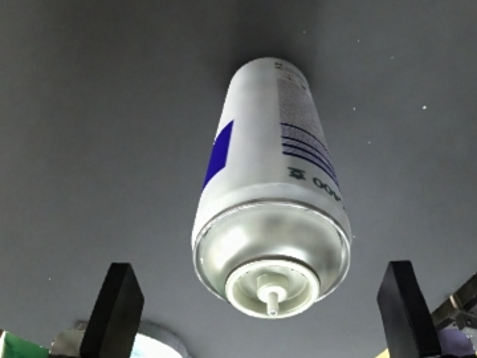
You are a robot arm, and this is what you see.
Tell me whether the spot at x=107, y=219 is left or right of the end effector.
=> Left
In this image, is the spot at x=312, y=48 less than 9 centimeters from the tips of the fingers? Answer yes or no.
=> No
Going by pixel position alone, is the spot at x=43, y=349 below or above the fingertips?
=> Below
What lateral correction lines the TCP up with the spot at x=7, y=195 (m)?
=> Left 0.274 meters
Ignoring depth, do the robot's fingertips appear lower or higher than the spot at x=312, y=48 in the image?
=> Lower
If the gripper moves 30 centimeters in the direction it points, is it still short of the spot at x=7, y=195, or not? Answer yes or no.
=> No
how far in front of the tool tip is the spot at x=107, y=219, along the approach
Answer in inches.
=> 6.4 inches
